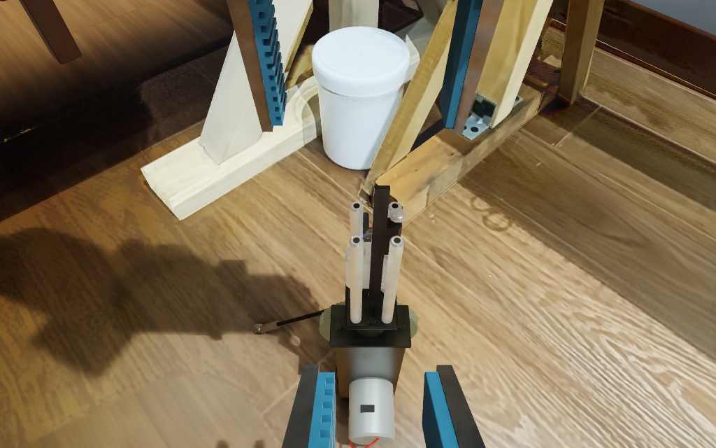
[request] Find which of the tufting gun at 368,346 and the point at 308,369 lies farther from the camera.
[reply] Checking the tufting gun at 368,346 against the point at 308,369, the farther from the camera turns out to be the tufting gun at 368,346.
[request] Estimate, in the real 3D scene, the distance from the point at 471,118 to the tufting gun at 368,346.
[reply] The point at 471,118 and the tufting gun at 368,346 sit about 396 mm from each other.
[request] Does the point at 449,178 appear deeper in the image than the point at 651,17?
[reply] No.
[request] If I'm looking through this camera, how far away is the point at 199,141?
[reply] The point at 199,141 is at a depth of 607 mm.
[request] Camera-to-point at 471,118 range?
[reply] The depth at the point at 471,118 is 617 mm.
